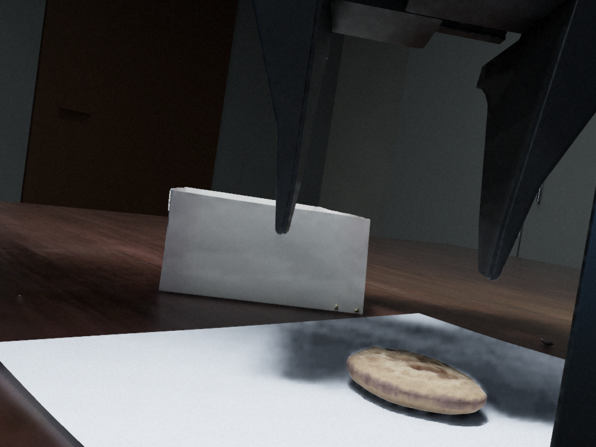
closest to lens, the white box at (211, 253) or the round cookie at (431, 381): round cookie
direct distance the white box at (211, 253)–the round cookie at (431, 381) (inches): 5.8
lens-to-surface at (282, 365) distance (inches): 7.1
the surface at (363, 22) depth from viewpoint (inches): 8.9
further back: the surface at (566, 231) or the surface at (472, 176): surface at (472, 176)
the surface at (240, 384) z distance from camera (inches): 6.1
nearer of the surface at (574, 56) and the surface at (500, 347): surface at (574, 56)
